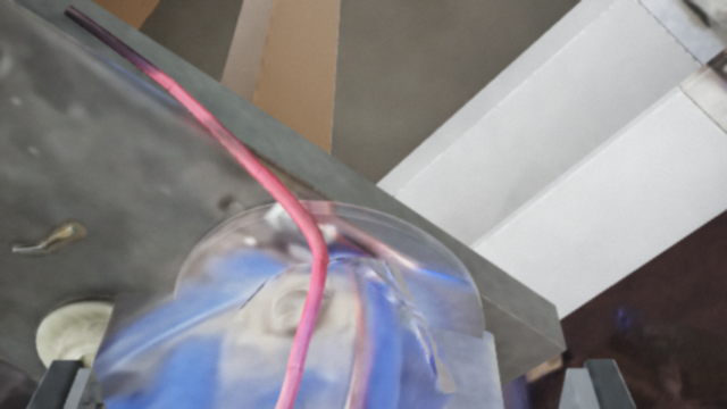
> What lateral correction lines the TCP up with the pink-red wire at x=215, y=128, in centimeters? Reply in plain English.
The lateral offset of the pink-red wire at x=215, y=128 from the gripper fingertips is 4.2 cm to the left.
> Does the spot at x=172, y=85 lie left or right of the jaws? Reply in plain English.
In this image, the spot at x=172, y=85 sits on the gripper's left.
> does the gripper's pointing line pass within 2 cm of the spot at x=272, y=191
nope
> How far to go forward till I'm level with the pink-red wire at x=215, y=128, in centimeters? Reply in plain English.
Along the gripper's pointing direction, the pink-red wire at x=215, y=128 lies ahead of the fingertips by 11.9 cm.
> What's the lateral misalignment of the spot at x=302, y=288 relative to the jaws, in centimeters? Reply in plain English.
In the left-right direction, the spot at x=302, y=288 is displaced from the claw by 1.6 cm to the left.
